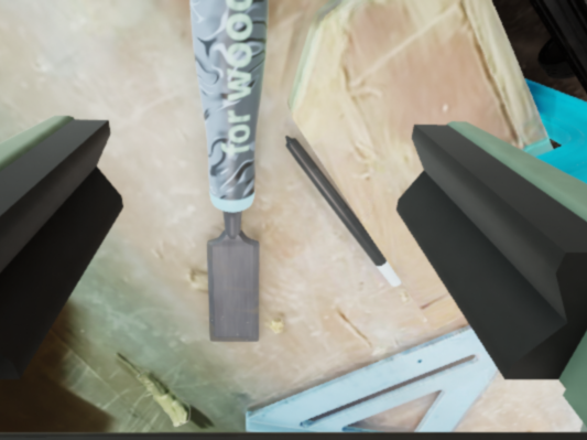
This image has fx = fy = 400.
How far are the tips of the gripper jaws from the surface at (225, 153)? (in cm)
10.5 centimeters
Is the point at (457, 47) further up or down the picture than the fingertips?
Up
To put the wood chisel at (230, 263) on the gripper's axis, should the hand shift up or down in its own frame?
Down
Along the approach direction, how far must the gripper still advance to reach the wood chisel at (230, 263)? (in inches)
4.5 inches
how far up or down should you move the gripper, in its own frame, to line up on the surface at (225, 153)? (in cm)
Down by 3.6 centimeters
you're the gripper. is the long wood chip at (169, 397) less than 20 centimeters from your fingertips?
No
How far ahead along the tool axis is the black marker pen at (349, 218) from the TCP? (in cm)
11.8 centimeters
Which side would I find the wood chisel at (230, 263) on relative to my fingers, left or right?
Left
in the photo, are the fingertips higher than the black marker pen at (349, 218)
Yes
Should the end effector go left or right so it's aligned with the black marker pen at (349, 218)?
Right
